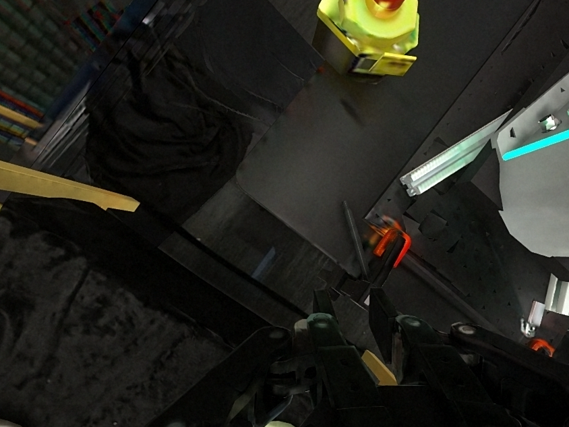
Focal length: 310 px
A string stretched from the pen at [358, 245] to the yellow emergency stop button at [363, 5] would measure 0.246 m.
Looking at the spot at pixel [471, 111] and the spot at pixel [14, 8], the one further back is the spot at pixel [14, 8].
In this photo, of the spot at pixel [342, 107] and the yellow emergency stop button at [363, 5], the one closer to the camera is the yellow emergency stop button at [363, 5].
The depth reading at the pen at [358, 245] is 0.356 m.
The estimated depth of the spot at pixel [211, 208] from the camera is 1.200 m.
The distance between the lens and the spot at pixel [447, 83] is 0.394 m.
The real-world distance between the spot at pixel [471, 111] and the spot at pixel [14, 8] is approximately 0.995 m.
